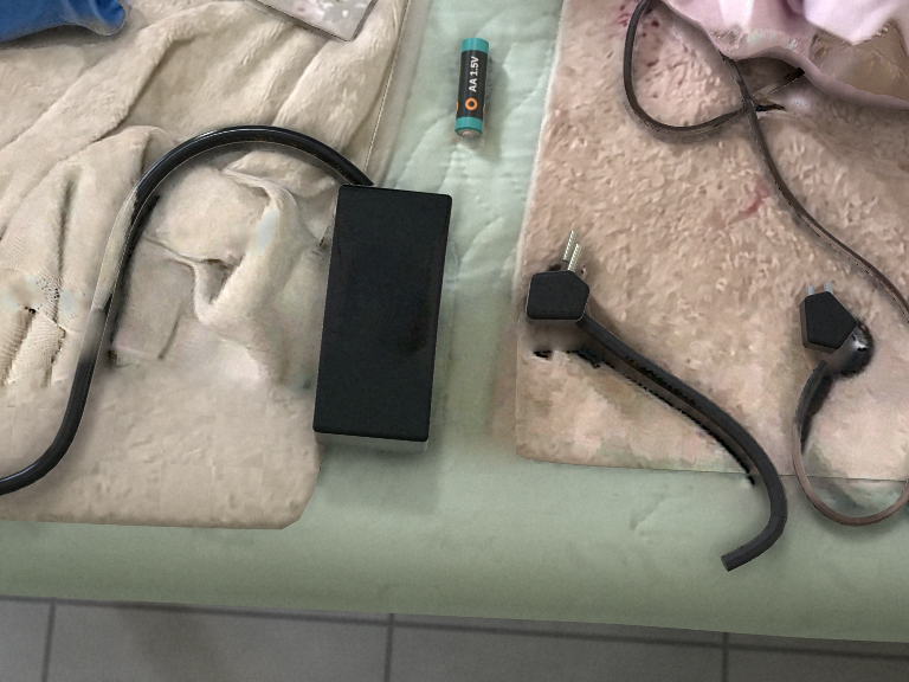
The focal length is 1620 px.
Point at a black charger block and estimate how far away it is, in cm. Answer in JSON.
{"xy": [360, 358], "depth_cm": 75.3}
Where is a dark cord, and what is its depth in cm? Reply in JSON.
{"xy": [703, 126], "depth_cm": 81.1}
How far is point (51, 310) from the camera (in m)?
0.774
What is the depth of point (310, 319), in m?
0.789
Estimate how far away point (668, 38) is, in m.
0.828
